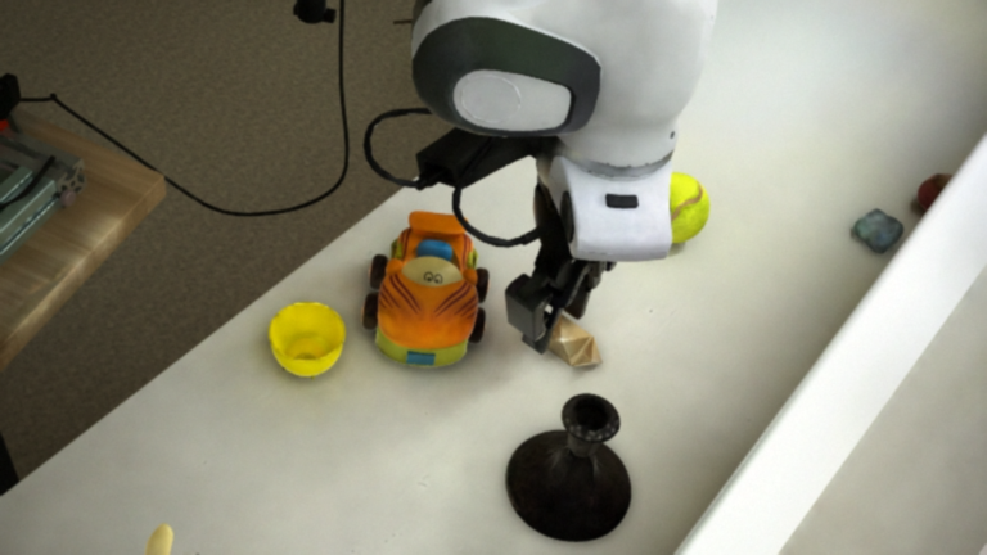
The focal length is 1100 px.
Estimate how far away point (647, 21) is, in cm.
61.5
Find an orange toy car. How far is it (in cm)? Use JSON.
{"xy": [431, 292], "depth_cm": 85.7}
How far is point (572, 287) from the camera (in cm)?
81.2
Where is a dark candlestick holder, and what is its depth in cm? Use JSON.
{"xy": [578, 492], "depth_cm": 80.3}
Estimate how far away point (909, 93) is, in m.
1.196
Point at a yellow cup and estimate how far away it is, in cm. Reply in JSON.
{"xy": [285, 333], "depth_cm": 87.5}
